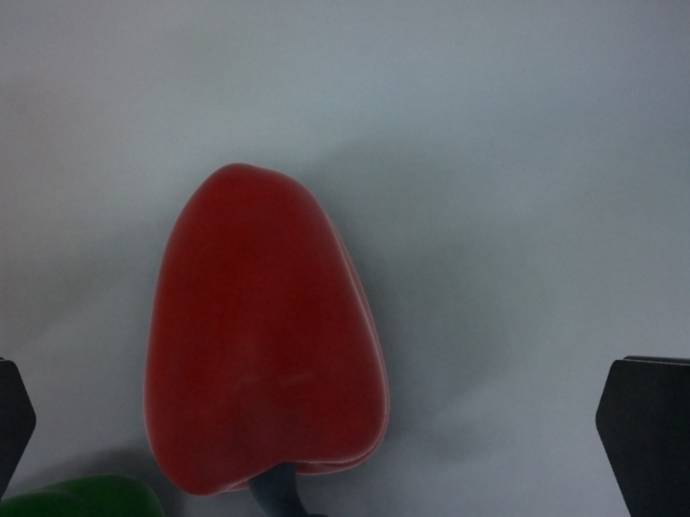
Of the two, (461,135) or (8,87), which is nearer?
(461,135)

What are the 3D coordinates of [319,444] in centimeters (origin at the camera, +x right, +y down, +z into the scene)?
(-0.6, 4.2, 15.2)

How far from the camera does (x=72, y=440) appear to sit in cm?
21.4

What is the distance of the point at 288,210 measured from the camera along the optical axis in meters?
0.17

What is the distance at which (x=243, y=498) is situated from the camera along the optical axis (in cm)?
20.0

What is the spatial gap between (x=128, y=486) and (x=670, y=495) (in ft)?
0.49

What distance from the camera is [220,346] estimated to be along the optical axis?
0.15m

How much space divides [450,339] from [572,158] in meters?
0.06

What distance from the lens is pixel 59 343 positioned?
0.724ft

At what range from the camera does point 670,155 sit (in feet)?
0.63

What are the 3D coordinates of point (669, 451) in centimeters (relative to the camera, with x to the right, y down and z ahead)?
(3.3, 2.0, 7.0)

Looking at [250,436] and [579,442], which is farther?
[579,442]

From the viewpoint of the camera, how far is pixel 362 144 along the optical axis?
0.692 feet

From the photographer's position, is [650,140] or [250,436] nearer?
[250,436]

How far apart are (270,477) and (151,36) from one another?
0.507 ft

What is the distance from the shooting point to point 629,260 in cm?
18.9

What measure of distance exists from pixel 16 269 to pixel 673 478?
21.5cm
